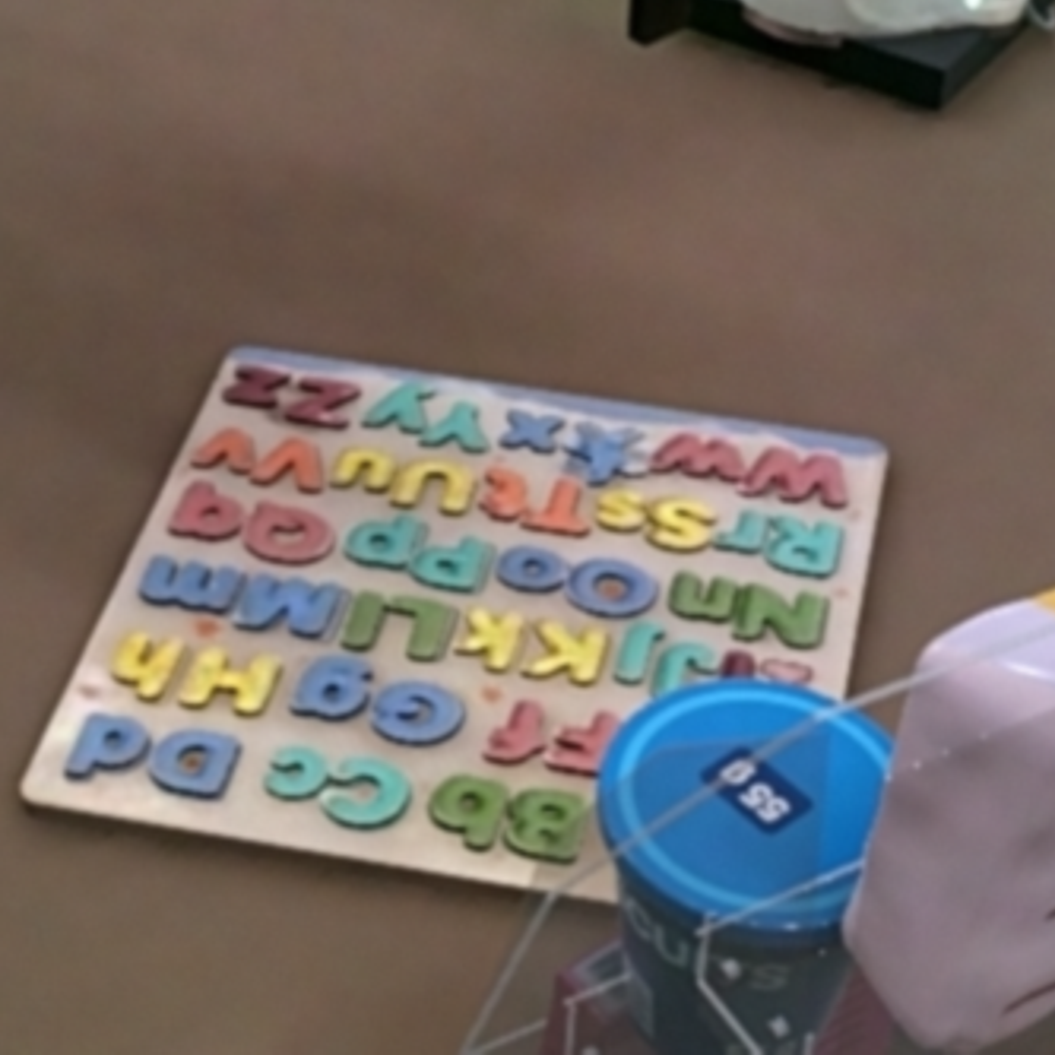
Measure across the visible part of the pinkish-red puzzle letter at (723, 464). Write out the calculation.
Actual size ≈ 8.4 cm
Opposite edges: (652, 455), (845, 481)
Size in the image = √((845 − 652)² + (481 − 455)²) = 195 px
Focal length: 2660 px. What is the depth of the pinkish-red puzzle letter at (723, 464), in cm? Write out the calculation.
Distance from the camera = focal length × actual size / size in the image = 2660 × 8.4 / 195 = 114.6 cm
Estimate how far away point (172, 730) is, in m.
1.010
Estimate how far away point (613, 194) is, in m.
1.355
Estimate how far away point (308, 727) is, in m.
1.014
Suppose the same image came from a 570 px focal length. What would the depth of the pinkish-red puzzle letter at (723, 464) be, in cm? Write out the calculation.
Distance from the camera = focal length × actual size / size in the image = 570 × 8.4 / 195 = 24.6 cm
